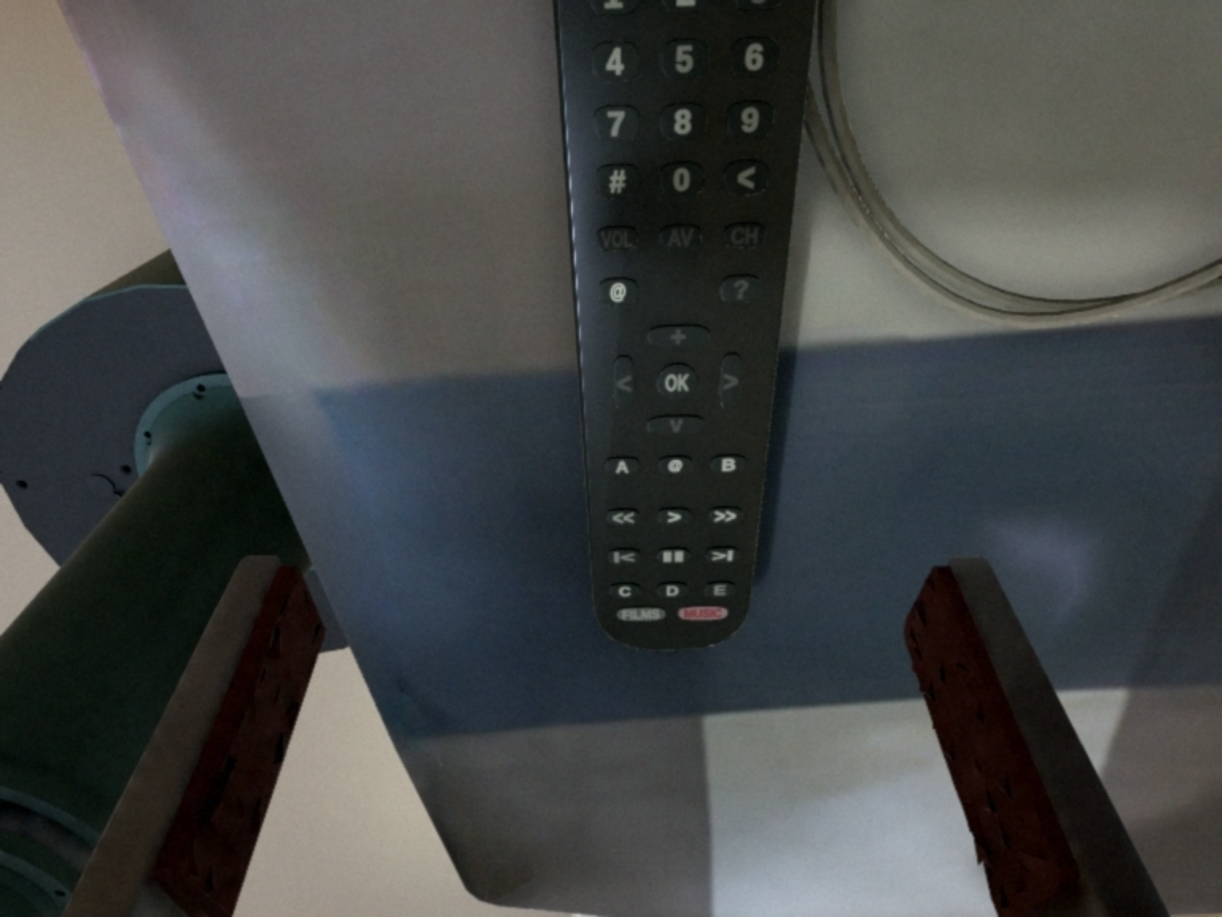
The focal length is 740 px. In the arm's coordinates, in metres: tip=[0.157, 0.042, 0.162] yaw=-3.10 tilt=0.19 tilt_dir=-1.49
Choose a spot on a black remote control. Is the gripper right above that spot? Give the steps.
Black remote control: pixel (675, 314)
Spot straight below the gripper: (615, 336)
Gap right in the picture ≈ 0.015 m
Gap up in the picture ≈ 0.005 m
Picture right, in the arm's axes = (cos(yaw), sin(yaw)) = (cos(-3.10), sin(-3.10)) = (-0.999, -0.042)
Picture up, in the arm's axes = (-sin(yaw), cos(yaw)) = (0.042, -0.999)
Move = gap right · picture right + gap up · picture up = 0.015 · (-0.999, -0.042) + 0.005 · (0.042, -0.999) = (-0.015, -0.006) m
New position = tip + move = (0.157, 0.042) + (-0.015, -0.006) = (0.142, 0.036) m
Length of the move = √((-0.015)² + (-0.006)²) = 0.016 m
Lined up (within 0.02 m)? 0.016 < 0.02, so yes
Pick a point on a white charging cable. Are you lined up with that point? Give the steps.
White charging cable: pixel (1050, 317)
Spot straight below the gripper: (615, 336)
Gap right in the picture ≈ 0.115 m
Gap up in the picture ≈ 0.001 m
Picture right, in the arm's axes = (cos(yaw), sin(yaw)) = (cos(-3.10), sin(-3.10)) = (-0.999, -0.042)
Picture up, in the arm's axes = (-sin(yaw), cos(yaw)) = (0.042, -0.999)
Move = gap right · picture right + gap up · picture up = 0.115 · (-0.999, -0.042) + 0.001 · (0.042, -0.999) = (-0.115, -0.006) m
New position = tip + move = (0.157, 0.042) + (-0.115, -0.006) = (0.042, 0.036) m
Length of the move = √((-0.115)² + (-0.006)²) = 0.115 m
Lined up (within 0.02 m)? 0.115 ≥ 0.02, so no
